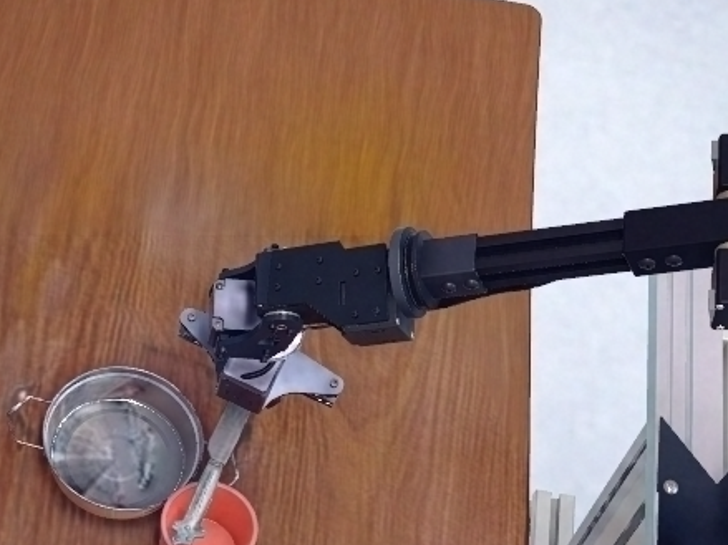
Query: So is the round metal container at (130, 454) further from the camera than 2.2 m, would you say?
Result: no
Query: Which lies at the greater depth: pixel (5, 96) or the grey knife at (186, 530)?
Result: pixel (5, 96)
Query: Not the pixel distance, the real one: how far is the round metal container at (130, 454) from the grey knife at (186, 530)? I need it in metres.
Result: 0.13 m
Query: For this image, determine the depth of pixel (443, 522). I need it in metres.
Result: 1.69 m
